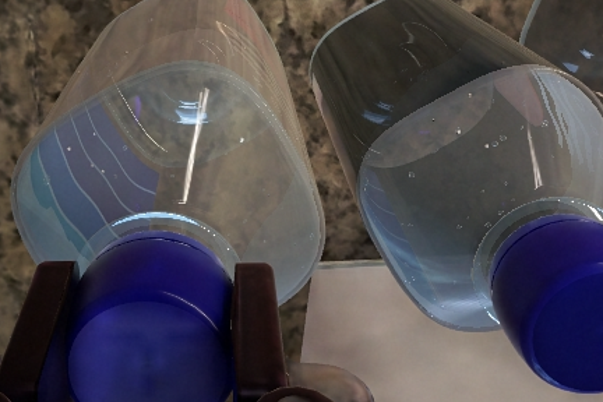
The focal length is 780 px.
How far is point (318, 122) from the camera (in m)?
0.321
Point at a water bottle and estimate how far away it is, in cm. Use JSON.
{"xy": [409, 148], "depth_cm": 18.4}
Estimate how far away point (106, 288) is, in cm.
12.3
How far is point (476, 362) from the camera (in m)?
0.237
